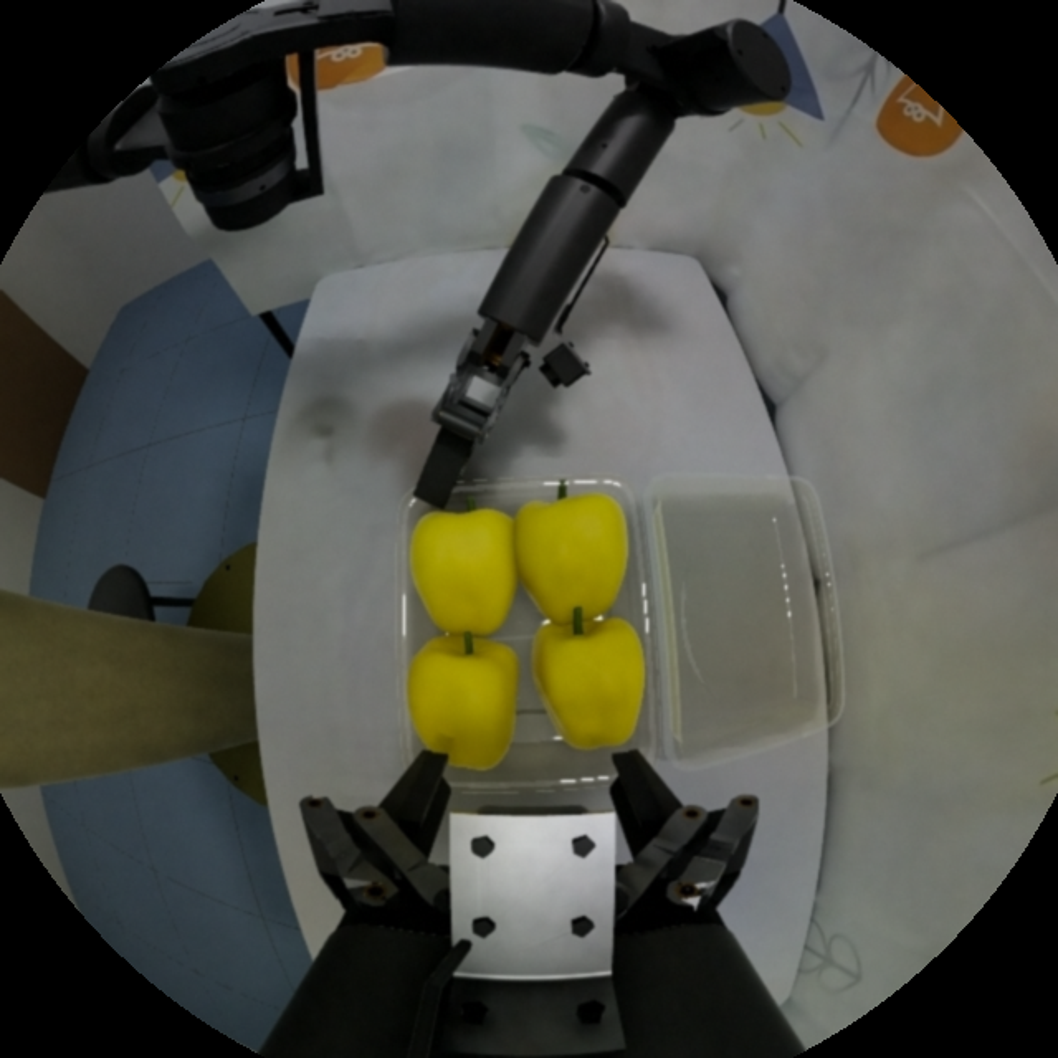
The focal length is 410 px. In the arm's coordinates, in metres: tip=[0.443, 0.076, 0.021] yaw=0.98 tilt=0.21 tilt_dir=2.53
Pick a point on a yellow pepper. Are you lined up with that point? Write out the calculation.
Yellow pepper: at (460, 678)
Going straight down, the gripper lands at: (529, 722)
Offset right in the picture ≈ -0.038 m
Offset up in the picture ≈ 0.039 m
Picture right, in the arm's axes = (cos(yaw), sin(yaw)) = (cos(0.98), sin(0.98)) = (0.557, 0.830)
Picture up, in the arm's axes = (-sin(yaw), cos(yaw)) = (-0.830, 0.557)
Move = offset right × picture right + offset up × picture up = -0.038 × (0.557, 0.830) + 0.039 × (-0.830, 0.557) = (-0.054, -0.010) m
Target = tip + move = (0.443, 0.076) + (-0.054, -0.010) = (0.389, 0.066) m
Length of the move = √((-0.054)² + (-0.010)²) = 0.055 m
Lined up (within 0.02 m)? 0.055 ≥ 0.02, so no
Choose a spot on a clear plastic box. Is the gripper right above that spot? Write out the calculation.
Clear plastic box: at (762, 622)
Going straight down, the gripper lands at: (529, 722)
Offset right in the picture ≈ 0.193 m
Offset up in the picture ≈ 0.067 m
Picture right, in the arm's axes = (cos(yaw), sin(yaw)) = (cos(0.98), sin(0.98)) = (0.557, 0.830)
Picture up, in the arm's axes = (-sin(yaw), cos(yaw)) = (-0.830, 0.557)
Move = offset right × picture right + offset up × picture up = 0.193 × (0.557, 0.830) + 0.067 × (-0.830, 0.557) = (0.052, 0.198) m
Target = tip + move = (0.443, 0.076) + (0.052, 0.198) = (0.495, 0.274) m
Length of the move = √(0.052² + 0.198²) = 0.205 m
Lined up (within 0.02 m)? 0.205 ≥ 0.02, so no
